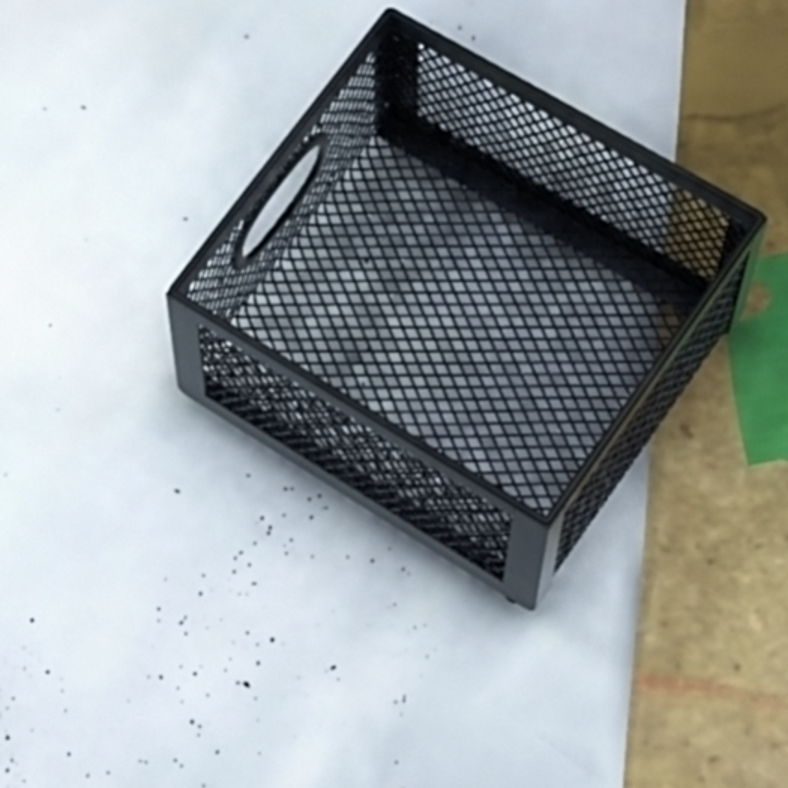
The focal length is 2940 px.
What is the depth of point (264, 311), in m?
0.790
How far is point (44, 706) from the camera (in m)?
0.752
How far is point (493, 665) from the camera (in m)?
0.743
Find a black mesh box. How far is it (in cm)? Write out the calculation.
Pixel: (521, 194)
Opposite edges: (261, 168), (660, 422)
Size in pixels = sqrt((660 - 261)^2 + (422 - 168)^2) = 473 px
Physical size: about 11.8 cm
Distance = focal length * physical size / size in pixels = 2940 * 11.8 / 473 = 73.3 cm
